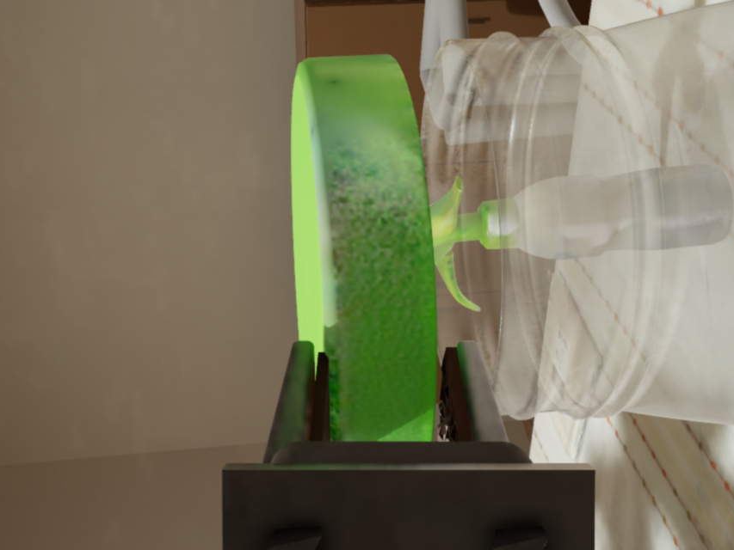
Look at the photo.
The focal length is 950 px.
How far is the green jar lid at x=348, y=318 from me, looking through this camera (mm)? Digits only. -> 168
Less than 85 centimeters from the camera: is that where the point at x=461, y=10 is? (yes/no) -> No
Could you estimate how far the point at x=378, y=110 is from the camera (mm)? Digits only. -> 180
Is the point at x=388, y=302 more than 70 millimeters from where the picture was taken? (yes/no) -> Yes
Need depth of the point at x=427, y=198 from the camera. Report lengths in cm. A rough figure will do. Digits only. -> 17
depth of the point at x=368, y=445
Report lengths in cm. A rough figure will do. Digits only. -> 8
